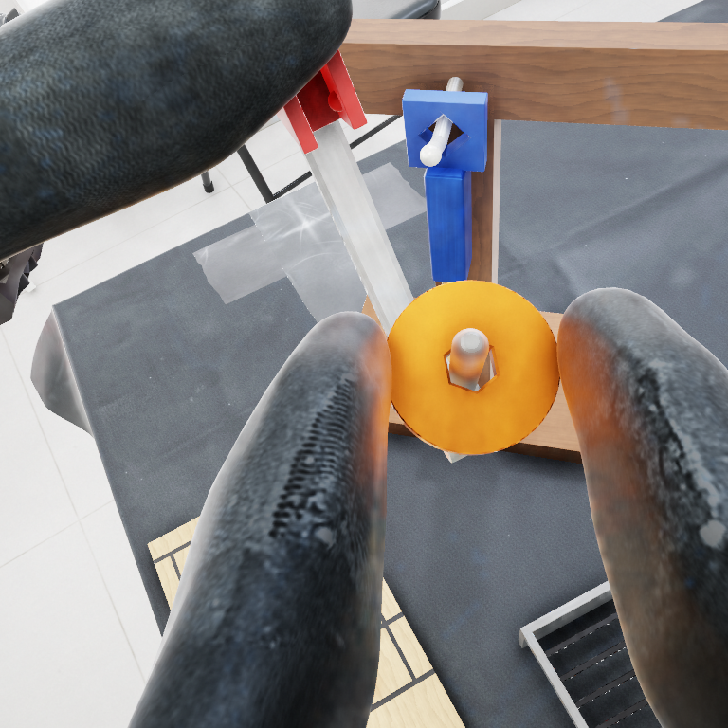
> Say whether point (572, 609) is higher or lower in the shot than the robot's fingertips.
lower
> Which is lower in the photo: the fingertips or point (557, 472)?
point (557, 472)
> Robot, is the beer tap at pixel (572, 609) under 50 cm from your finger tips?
yes
